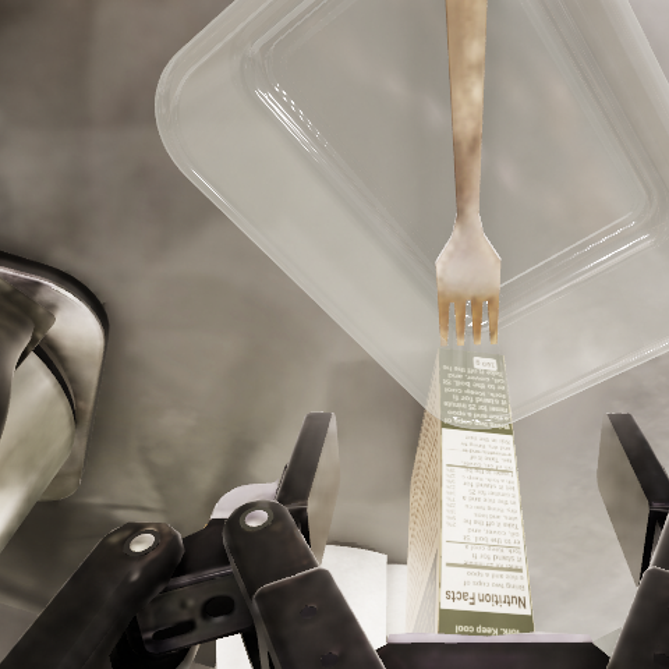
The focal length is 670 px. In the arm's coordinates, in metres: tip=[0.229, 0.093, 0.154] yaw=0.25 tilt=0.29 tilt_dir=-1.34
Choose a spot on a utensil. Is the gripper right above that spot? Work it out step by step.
Utensil: at (467, 22)
Spot straight below the gripper: (457, 225)
Error right in the picture ≈ 0.002 m
Error up in the picture ≈ 0.072 m
Picture right, in the arm's axes = (cos(yaw), sin(yaw)) = (cos(0.25), sin(0.25)) = (0.969, 0.247)
Picture up, in the arm's axes = (-sin(yaw), cos(yaw)) = (-0.247, 0.969)
Move = error right × picture right + error up × picture up = 0.002 × (0.969, 0.247) + 0.072 × (-0.247, 0.969) = (-0.016, 0.070) m
New position = tip + move = (0.229, 0.093) + (-0.016, 0.070) = (0.213, 0.163) m
Distance to move = √((-0.016)² + 0.070²) = 0.072 m
Lined up (within 0.02 m)? 0.072 ≥ 0.02, so no
